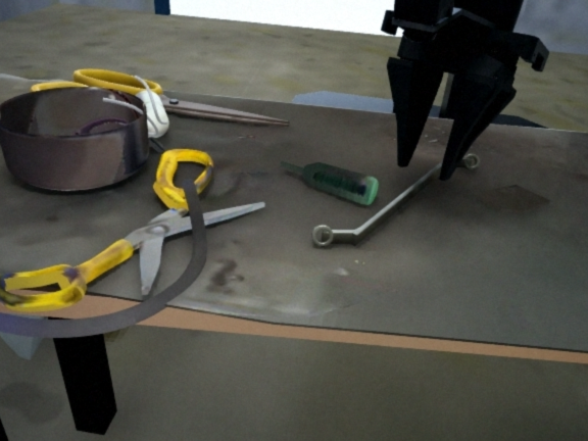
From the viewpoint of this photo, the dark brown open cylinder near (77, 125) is 440 mm away.
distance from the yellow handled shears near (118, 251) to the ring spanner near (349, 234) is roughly 141 mm
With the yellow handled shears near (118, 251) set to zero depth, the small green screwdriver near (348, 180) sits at 85 mm.
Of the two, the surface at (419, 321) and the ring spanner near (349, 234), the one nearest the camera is the surface at (419, 321).
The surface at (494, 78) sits 309 mm from the camera.
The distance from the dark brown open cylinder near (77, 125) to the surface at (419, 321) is 335 mm.
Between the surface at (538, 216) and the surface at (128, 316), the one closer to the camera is the surface at (128, 316).
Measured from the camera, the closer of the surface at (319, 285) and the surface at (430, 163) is the surface at (319, 285).
